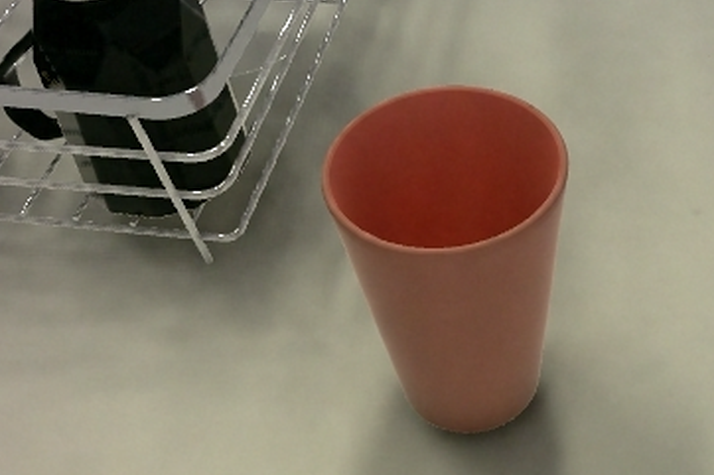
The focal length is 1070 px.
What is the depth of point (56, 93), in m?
0.44
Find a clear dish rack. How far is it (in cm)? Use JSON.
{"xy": [231, 56], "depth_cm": 45.5}
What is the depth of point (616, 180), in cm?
55.5
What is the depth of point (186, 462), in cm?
45.7
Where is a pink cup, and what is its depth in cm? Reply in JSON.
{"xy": [482, 257], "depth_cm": 35.7}
